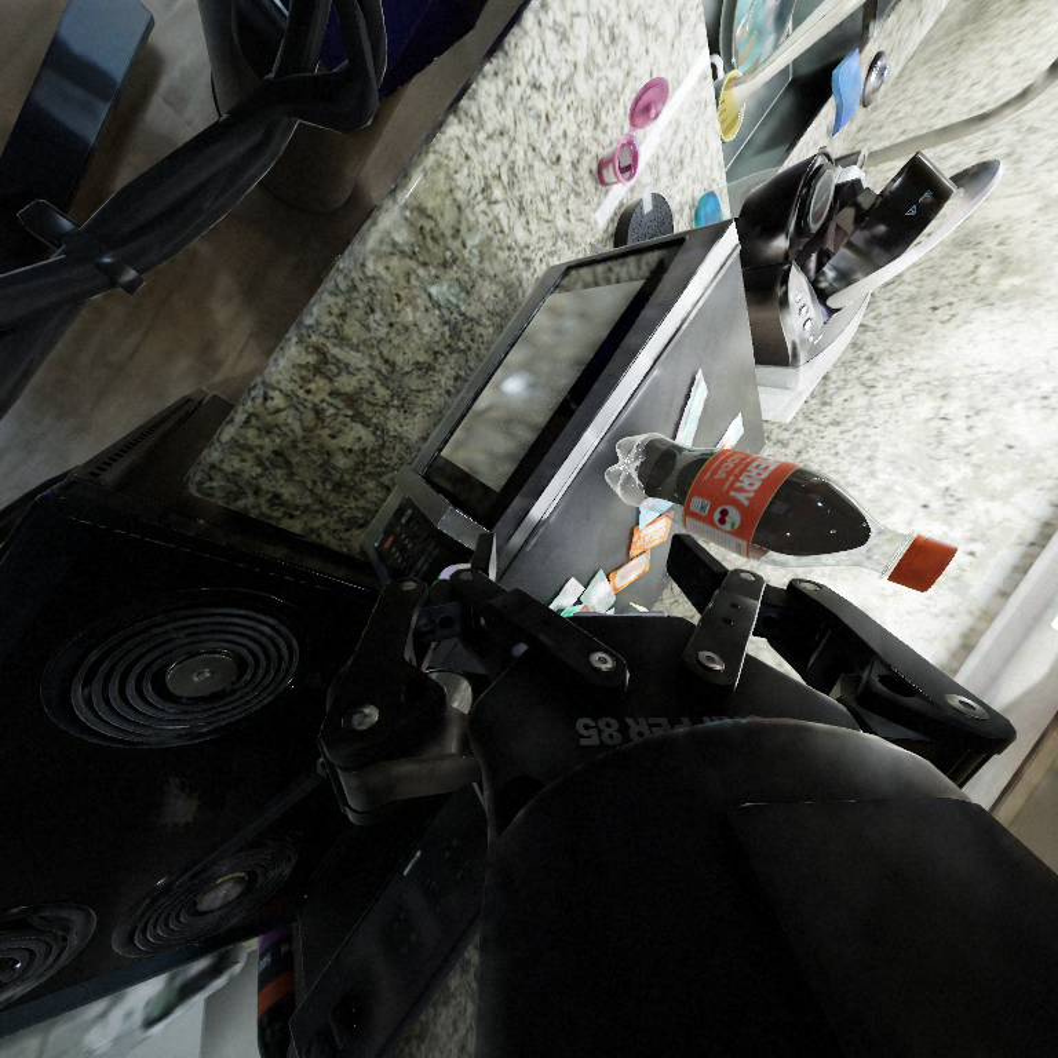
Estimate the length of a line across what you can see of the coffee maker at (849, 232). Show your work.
Physical span ≈ 17.0 cm
Edge pixels: (789, 167), (891, 277)
Apparent span = sqrt((891 - 789)^2 + (277 - 167)^2) = 150 px
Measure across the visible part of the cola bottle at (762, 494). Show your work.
Physical span ≈ 7.0 cm
Edge pixels: (745, 557), (773, 458)
Apparent span = sqrt((773 - 745)^2 + (557 - 458)^2) = 103 px
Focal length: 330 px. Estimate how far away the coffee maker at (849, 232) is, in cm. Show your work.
Distance = focal length * physical span / apparent span = 330 * 17.0 / 150 = 37.4 cm
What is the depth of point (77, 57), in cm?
60.9
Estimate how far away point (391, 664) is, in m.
0.077
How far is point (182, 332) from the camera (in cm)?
86.7
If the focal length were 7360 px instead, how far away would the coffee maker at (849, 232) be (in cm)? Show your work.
Distance = focal length * physical span / apparent span = 7360 * 17.0 / 150 = 834.1 cm
